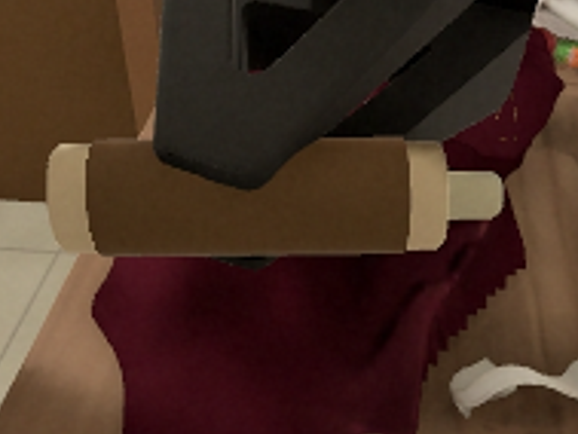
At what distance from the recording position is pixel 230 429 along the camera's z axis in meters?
0.313

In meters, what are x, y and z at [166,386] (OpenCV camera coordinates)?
(-0.053, 0.073, 0.331)

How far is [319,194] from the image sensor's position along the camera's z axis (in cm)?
9.8

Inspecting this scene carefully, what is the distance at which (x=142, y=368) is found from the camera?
34.2 cm

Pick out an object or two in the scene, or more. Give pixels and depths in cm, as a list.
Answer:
- brown thread spool (313, 209): 9.8 cm

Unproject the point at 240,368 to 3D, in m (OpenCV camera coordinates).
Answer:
(-0.021, 0.065, 0.332)

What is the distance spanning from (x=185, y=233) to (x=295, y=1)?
0.068 meters

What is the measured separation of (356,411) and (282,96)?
248mm

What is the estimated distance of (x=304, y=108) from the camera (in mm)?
99

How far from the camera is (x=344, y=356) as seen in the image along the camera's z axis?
34.2 cm

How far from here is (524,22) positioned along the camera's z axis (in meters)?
0.147

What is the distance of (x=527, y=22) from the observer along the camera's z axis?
0.147 metres

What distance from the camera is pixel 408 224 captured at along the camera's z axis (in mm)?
99

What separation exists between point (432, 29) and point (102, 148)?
0.049 metres
